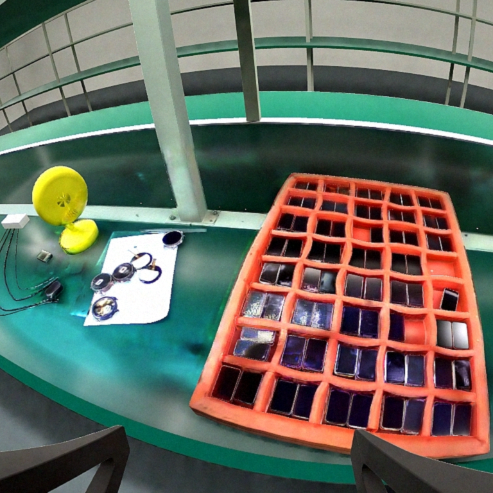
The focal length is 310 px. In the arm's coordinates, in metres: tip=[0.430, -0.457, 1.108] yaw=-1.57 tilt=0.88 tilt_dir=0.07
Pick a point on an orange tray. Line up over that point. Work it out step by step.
Orange tray: pixel (262, 423)
Where the gripper would land: (283, 489)
Offset right in the picture ≈ -0.006 m
Offset up in the picture ≈ 0.059 m
Picture right, in the arm's axes = (cos(yaw), sin(yaw)) = (cos(-1.57), sin(-1.57)) = (0.001, -1.000)
Picture up, in the arm's axes = (-sin(yaw), cos(yaw)) = (1.000, 0.001)
Move = offset right · picture right + offset up · picture up = -0.006 · (0.001, -1.000) + 0.059 · (1.000, 0.001) = (0.059, 0.006) m
New position = tip + move = (0.430, -0.457) + (0.059, 0.006) = (0.489, -0.451) m
Distance to move = √(0.059² + 0.006²) = 0.059 m
Lined up before moving (within 0.02 m)? 0.059 ≥ 0.02, so no
